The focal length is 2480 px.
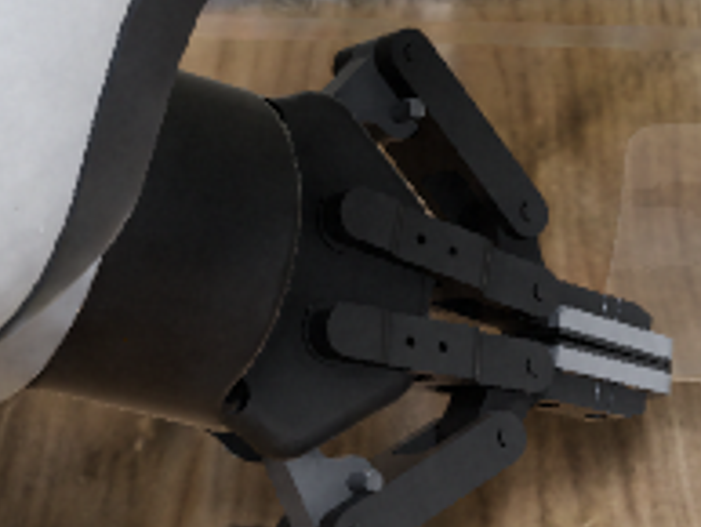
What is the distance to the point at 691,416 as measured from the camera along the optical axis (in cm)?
66.4

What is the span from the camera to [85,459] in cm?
67.0

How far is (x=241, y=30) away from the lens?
832 mm

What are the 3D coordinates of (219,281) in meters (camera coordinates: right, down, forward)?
(-0.027, 0.004, 0.511)

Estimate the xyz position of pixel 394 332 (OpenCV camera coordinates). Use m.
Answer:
(0.010, 0.015, 0.556)

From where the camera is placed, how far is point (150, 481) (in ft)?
2.169

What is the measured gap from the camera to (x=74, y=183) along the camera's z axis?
1.156ft

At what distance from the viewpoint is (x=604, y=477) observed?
649 millimetres

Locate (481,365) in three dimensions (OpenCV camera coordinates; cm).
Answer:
(3.0, 2.3, 57.6)

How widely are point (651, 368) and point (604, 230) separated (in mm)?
128

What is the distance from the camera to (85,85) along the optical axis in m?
0.341

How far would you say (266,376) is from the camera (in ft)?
1.781

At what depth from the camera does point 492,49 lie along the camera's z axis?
81.0 cm
